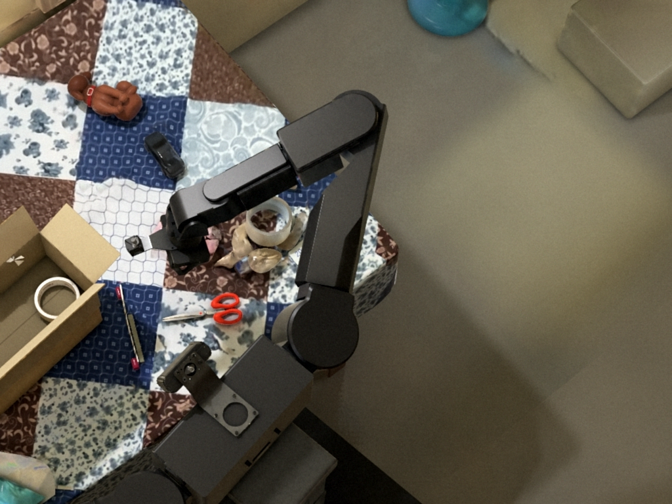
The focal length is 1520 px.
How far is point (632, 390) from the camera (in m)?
3.599
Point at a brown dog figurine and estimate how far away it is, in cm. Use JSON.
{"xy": [126, 100], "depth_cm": 297.8}
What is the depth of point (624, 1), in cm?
379.8
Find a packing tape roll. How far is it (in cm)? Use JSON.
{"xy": [283, 235], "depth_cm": 289.6}
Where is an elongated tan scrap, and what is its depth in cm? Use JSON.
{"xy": [237, 245], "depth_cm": 291.5}
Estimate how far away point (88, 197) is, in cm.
295.4
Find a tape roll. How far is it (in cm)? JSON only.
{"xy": [73, 287], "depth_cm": 275.5}
